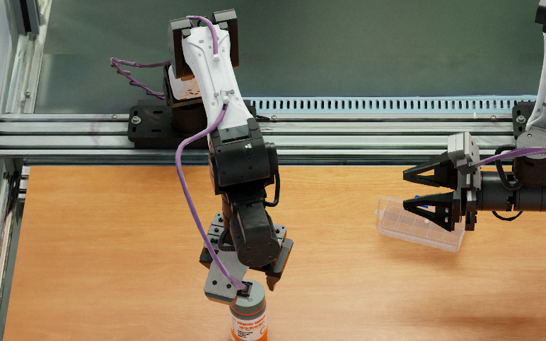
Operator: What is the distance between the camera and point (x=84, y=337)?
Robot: 9.0 ft
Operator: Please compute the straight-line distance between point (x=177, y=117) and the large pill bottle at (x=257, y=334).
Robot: 1.4 ft
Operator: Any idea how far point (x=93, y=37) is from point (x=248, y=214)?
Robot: 2.8 ft
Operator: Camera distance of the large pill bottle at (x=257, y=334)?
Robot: 8.8 ft
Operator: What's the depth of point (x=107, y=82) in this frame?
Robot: 10.2 ft
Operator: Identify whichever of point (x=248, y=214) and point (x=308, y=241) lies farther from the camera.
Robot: point (x=308, y=241)
